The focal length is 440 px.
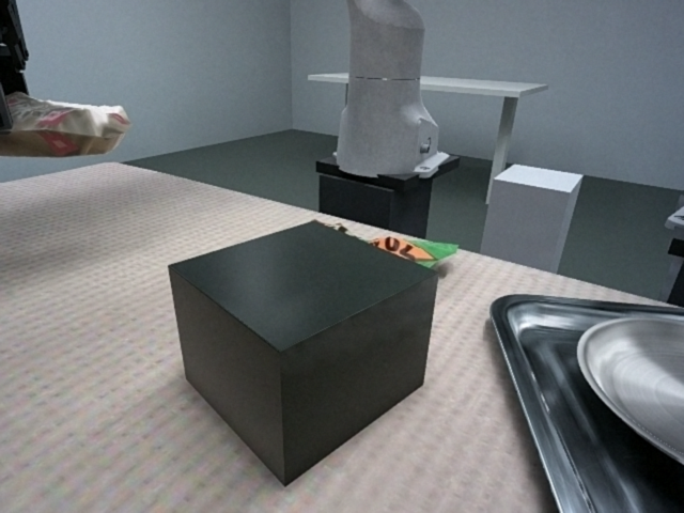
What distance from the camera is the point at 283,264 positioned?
247mm

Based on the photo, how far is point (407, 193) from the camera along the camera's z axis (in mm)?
702

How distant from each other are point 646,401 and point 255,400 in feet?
0.69

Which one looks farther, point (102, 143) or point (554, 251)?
point (554, 251)

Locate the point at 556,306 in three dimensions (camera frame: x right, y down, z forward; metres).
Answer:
(0.166, 0.038, 0.340)

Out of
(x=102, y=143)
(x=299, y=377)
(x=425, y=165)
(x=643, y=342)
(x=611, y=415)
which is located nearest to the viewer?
(x=299, y=377)

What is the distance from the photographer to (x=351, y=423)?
235mm

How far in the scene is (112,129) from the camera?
0.36 metres

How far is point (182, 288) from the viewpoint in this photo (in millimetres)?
237

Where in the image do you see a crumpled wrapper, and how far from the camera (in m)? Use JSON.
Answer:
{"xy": [42, 134], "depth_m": 0.328}

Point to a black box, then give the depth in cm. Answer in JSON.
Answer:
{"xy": [347, 356], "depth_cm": 21.2}

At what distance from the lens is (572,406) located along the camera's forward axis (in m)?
0.27

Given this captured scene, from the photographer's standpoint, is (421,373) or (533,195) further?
(533,195)

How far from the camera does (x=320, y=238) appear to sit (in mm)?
281

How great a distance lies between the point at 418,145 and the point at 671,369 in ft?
1.62

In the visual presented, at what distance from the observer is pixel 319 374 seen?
201 millimetres

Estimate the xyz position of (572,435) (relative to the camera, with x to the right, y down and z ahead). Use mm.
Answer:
(128, 100, 245)

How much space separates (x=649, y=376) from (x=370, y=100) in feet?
1.67

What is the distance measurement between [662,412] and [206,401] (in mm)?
251
